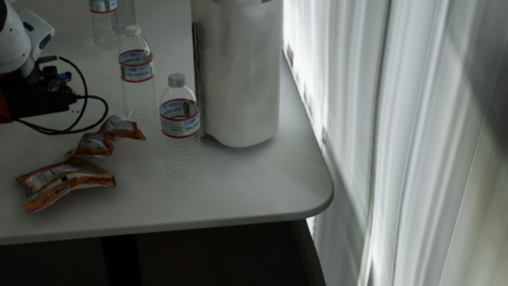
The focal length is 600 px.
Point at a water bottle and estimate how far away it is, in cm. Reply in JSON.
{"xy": [137, 55], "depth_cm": 109.8}
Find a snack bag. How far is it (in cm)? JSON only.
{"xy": [42, 191], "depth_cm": 97.3}
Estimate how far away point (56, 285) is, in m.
1.817
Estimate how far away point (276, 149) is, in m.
1.122
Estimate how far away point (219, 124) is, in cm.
109.1
